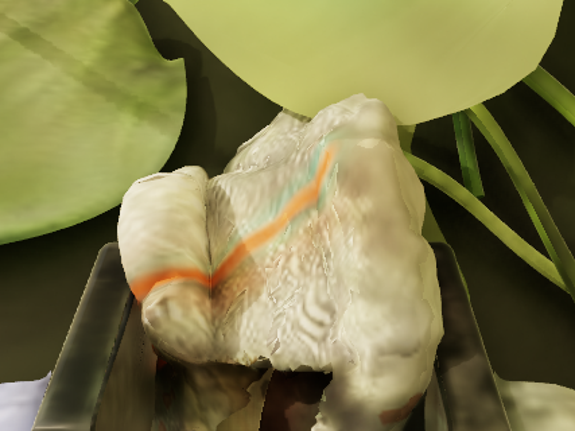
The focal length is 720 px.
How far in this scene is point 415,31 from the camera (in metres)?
0.116

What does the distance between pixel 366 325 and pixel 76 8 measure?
0.411 feet

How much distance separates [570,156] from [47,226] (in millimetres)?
123

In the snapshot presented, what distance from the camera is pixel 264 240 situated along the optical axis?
0.311 feet

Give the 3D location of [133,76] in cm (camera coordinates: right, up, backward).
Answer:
(-3.7, 3.3, -17.2)

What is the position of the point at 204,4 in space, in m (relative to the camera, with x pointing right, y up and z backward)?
(-0.013, 0.033, -0.114)

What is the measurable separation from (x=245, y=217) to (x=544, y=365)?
9.1cm

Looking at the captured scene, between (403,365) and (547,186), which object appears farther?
(547,186)

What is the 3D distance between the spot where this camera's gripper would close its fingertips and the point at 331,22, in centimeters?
4.3

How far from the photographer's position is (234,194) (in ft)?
0.331

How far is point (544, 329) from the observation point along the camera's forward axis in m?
0.159

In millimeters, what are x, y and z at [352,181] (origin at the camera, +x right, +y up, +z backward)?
(8, 4, -89)

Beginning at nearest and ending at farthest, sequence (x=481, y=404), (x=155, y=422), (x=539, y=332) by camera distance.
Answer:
(x=481, y=404)
(x=155, y=422)
(x=539, y=332)

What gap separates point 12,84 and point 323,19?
8.2cm

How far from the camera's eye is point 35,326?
0.515ft

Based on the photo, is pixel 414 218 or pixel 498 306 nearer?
pixel 414 218

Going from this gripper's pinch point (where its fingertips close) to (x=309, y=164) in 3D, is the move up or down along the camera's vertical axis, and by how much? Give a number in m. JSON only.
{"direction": "up", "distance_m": 0.018}

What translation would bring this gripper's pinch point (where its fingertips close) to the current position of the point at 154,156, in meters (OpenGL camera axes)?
(-0.029, 0.025, -0.057)

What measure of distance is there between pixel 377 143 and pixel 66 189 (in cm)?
8.9

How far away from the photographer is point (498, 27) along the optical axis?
0.381 feet

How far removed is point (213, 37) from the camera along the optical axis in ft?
0.367

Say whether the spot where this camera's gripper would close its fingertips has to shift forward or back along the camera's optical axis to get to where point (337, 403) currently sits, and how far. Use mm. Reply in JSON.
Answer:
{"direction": "back", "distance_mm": 31}

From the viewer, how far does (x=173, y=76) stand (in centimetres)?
17.5

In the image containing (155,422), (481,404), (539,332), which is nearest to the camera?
(481,404)

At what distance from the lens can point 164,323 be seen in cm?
8.8

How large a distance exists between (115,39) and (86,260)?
0.175 feet

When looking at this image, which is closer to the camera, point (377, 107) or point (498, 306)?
point (377, 107)
